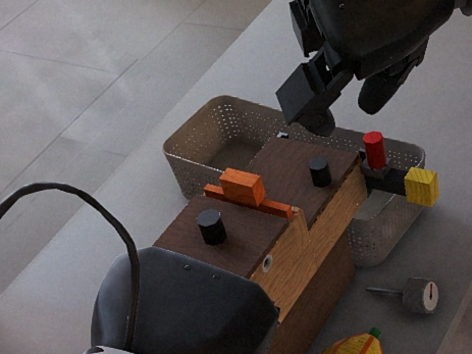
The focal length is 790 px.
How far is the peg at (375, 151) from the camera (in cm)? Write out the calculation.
True size ≈ 2.8 cm
Edges: (372, 131), (378, 168)
Apparent size = √((378 - 372)² + (168 - 131)²) = 37 px
Distance = focal length × true size / apparent size = 790 × 2.8 / 37 = 59.8 cm
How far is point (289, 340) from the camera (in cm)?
58.8
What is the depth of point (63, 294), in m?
0.739
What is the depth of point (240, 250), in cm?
52.8
